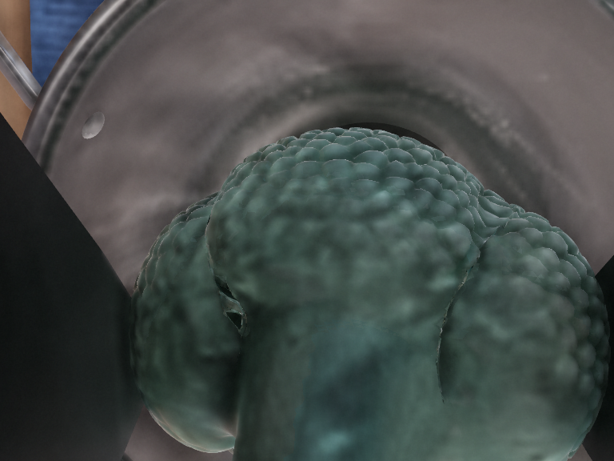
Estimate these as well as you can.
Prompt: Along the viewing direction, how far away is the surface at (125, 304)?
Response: 3.4 inches

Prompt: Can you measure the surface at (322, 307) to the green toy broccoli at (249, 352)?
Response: 0.4 inches

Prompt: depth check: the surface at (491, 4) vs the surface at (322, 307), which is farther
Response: the surface at (491, 4)

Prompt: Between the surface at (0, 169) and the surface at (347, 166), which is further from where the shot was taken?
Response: the surface at (347, 166)

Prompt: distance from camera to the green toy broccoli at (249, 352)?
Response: 3.0 inches

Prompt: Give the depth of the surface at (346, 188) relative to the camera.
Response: 2.9 inches

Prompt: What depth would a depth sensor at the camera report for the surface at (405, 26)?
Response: 4.5 inches

